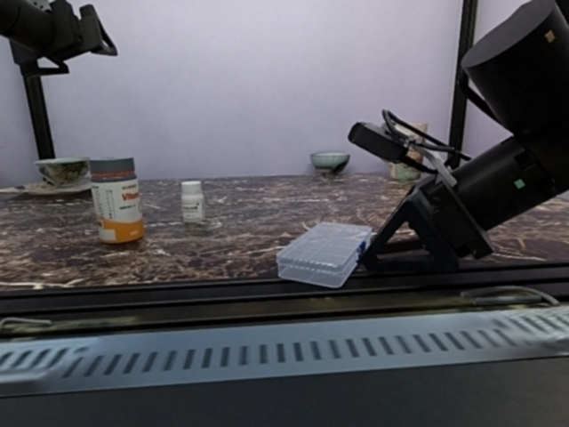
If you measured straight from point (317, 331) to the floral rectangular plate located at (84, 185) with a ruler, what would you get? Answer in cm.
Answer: That's roughly 81.0 cm.
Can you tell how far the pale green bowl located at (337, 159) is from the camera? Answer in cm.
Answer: The depth is 92.5 cm.
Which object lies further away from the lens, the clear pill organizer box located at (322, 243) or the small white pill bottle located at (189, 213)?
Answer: The small white pill bottle is the more distant one.
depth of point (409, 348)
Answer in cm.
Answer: The camera is 20.7 cm from point (409, 348).
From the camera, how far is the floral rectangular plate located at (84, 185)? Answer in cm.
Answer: About 83.4 cm.
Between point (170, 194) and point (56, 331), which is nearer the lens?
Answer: Point (56, 331) is in front.
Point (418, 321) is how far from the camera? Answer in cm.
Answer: 23.5 cm, roughly.
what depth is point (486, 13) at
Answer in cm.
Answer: Its depth is about 92.5 cm.
